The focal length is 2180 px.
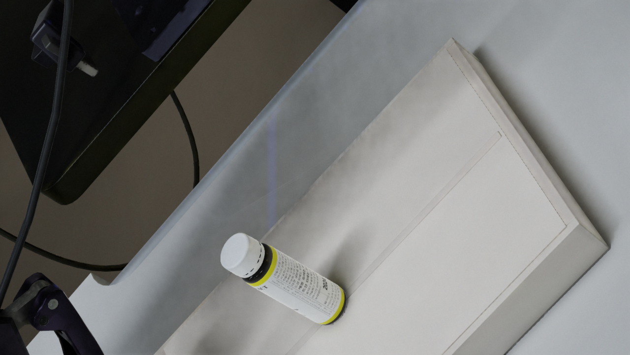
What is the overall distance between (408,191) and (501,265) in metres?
0.096

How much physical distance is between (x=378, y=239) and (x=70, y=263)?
38.7cm

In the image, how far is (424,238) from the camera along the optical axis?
3.825 feet

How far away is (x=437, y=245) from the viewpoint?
1156mm

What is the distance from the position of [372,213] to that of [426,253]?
0.187 ft

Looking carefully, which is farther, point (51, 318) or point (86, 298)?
point (86, 298)

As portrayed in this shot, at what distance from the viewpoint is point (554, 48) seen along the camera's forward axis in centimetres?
120.1

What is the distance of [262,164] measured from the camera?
1343 mm

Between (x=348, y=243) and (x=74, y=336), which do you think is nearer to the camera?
(x=74, y=336)

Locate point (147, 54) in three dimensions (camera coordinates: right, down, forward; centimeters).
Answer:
(-10.8, -7.9, 141.1)

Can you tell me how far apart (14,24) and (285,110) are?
30.4 cm

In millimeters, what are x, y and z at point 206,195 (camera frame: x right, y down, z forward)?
(-68, 11, 1370)

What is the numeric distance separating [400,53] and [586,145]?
180mm

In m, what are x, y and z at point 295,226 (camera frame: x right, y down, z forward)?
(-0.011, 0.028, 1.248)

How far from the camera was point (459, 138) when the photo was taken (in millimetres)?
1181

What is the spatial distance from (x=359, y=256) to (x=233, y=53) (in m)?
1.541

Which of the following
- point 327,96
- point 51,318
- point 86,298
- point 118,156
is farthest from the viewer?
point 118,156

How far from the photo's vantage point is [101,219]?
9.080ft

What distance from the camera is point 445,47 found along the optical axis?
1.225 m

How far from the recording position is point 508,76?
3.996 feet

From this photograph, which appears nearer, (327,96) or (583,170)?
(583,170)

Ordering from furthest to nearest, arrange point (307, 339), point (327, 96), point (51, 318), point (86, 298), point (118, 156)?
1. point (118, 156)
2. point (86, 298)
3. point (327, 96)
4. point (307, 339)
5. point (51, 318)

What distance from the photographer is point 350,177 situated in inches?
48.51
